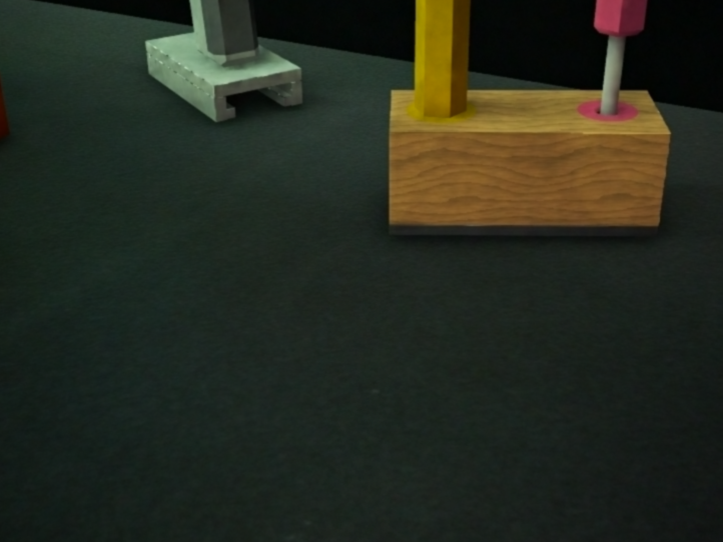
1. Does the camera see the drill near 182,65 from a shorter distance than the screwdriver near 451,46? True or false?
False.
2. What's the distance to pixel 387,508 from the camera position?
322 millimeters.
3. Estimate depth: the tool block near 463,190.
464 millimeters.
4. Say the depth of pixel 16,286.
442 millimeters.
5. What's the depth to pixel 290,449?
347 millimeters.
